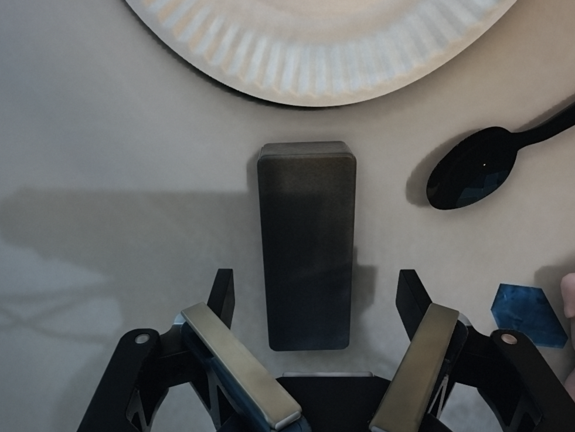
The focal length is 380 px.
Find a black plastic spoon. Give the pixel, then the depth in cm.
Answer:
[455, 179], 21.9 cm

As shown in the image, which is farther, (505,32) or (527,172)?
(527,172)

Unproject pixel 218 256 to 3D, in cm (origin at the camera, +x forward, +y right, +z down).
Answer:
(24.7, -4.5, 2.6)

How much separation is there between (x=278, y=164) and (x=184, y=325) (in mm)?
90

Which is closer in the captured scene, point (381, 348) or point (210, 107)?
point (210, 107)

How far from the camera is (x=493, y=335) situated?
0.136 meters

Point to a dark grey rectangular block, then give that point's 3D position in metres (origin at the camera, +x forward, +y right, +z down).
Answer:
(305, 271), at (0.216, 0.010, 0.032)

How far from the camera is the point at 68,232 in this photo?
0.241 metres

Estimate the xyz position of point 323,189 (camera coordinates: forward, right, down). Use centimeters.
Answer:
(19.7, 1.9, -1.4)

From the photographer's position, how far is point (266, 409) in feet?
0.329

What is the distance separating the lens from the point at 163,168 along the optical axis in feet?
0.736

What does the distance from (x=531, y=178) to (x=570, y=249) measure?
2.41 inches

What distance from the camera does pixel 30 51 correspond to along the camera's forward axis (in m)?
0.200

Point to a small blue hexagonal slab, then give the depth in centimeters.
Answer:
[533, 316], 26.5 centimeters

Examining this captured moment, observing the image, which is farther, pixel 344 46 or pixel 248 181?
pixel 248 181

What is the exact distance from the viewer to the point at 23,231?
0.788 ft

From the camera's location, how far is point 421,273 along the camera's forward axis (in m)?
0.252

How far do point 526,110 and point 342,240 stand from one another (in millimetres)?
126

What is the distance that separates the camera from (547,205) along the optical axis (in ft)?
0.766
